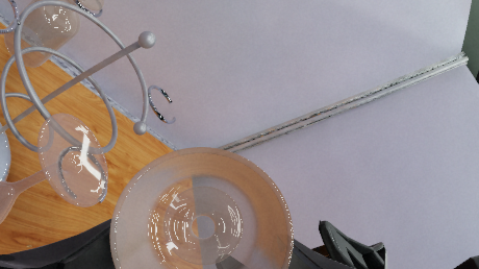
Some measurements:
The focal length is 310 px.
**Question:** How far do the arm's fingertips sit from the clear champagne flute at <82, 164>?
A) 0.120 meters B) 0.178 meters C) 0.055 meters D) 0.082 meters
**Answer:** A

